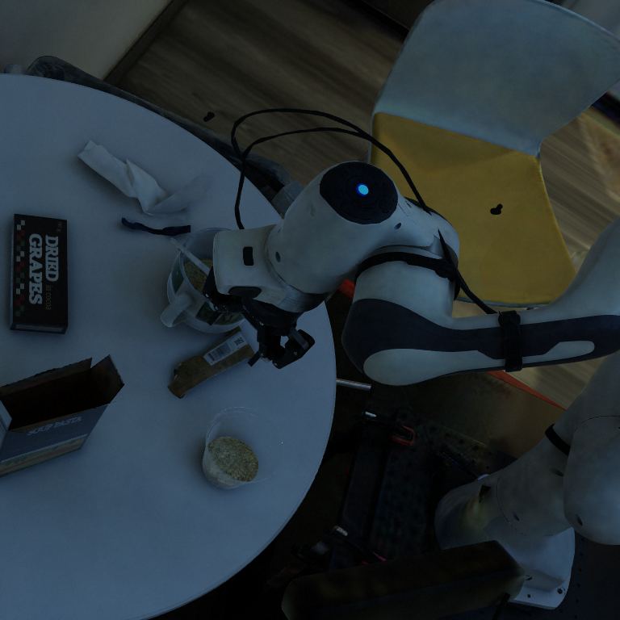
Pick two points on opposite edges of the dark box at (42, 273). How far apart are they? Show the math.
Physical size ≈ 6.8 cm
Edge pixels: (10, 273), (67, 274)
Apparent size = √((67 − 10)² + (274 − 273)²) = 57 px
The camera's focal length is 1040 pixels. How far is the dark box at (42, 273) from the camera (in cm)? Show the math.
Depth = focal length × physical size / apparent size = 1040 × 6.8 / 57 = 124.1 cm
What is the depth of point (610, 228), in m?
0.950
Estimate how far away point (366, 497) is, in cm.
152.0
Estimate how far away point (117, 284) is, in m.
1.332
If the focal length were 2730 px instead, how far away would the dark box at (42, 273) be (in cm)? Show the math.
Depth = focal length × physical size / apparent size = 2730 × 6.8 / 57 = 325.7 cm
